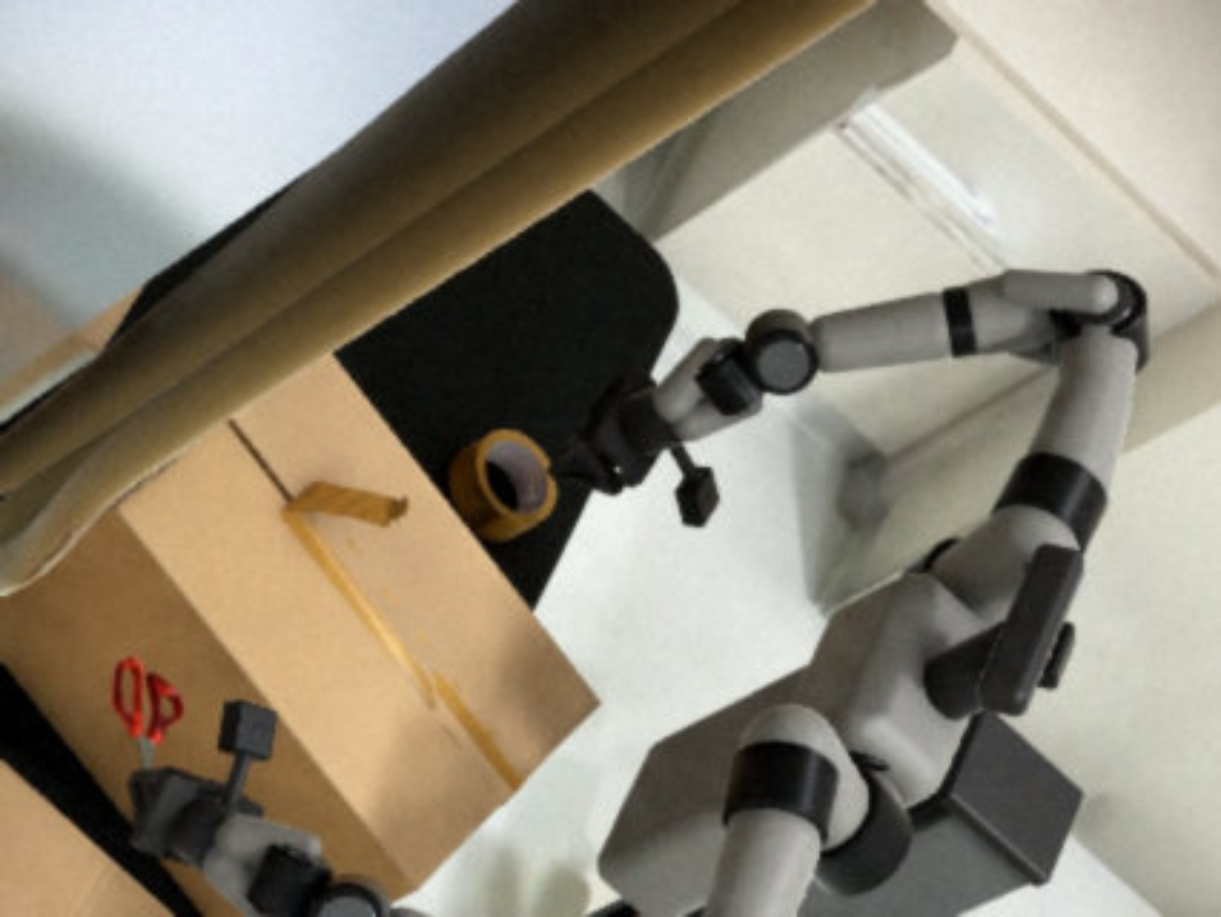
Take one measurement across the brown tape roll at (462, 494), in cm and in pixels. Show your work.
True span ≈ 9.3 cm
Edges: (475, 442), (527, 528)
Span in pixels = √((527 − 475)² + (528 − 442)²) = 100 px
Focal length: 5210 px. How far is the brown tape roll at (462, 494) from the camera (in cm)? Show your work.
Distance from the camera = focal length × true span / span in pixels = 5210 × 9.3 / 100 = 484.5 cm
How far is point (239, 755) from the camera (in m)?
4.17
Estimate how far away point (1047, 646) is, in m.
4.30
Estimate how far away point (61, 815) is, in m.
4.46
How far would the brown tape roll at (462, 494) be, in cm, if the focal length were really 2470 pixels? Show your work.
Distance from the camera = focal length × true span / span in pixels = 2470 × 9.3 / 100 = 229.7 cm
